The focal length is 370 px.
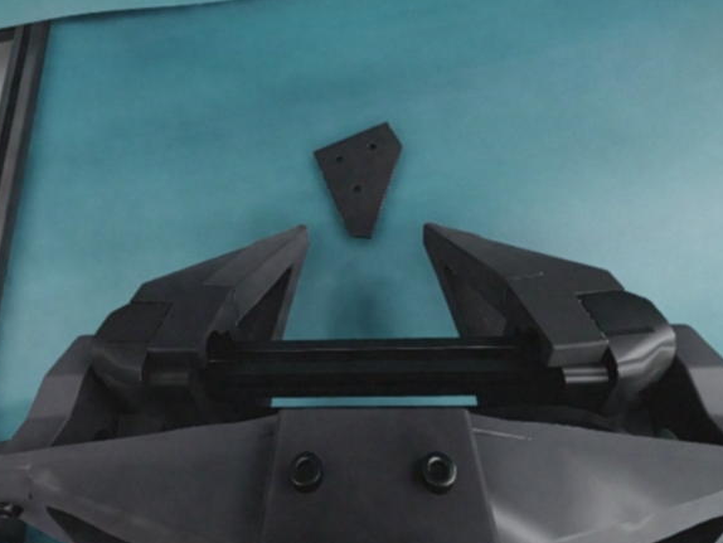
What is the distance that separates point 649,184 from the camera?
19.6 centimetres

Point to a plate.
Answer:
(363, 217)

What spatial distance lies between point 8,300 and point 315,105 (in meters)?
0.204

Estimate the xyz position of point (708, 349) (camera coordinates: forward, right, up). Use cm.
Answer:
(8.3, 7.4, -1.7)

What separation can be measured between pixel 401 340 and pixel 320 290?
0.103m

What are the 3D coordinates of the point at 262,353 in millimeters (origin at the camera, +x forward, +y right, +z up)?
(90, -24, -20)

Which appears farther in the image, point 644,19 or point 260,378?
point 644,19

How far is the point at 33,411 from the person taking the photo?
7.8 cm

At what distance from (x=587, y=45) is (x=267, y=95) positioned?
0.199m

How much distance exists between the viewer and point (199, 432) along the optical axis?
0.204 feet

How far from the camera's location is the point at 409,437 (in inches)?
2.04

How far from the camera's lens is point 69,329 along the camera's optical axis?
0.190 m

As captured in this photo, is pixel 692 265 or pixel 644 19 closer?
pixel 692 265

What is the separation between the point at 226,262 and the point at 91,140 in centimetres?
19.7

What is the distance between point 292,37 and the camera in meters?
0.247

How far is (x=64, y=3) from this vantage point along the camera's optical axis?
243 mm

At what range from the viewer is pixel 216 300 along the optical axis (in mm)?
89

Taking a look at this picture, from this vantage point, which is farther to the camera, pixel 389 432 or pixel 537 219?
pixel 537 219
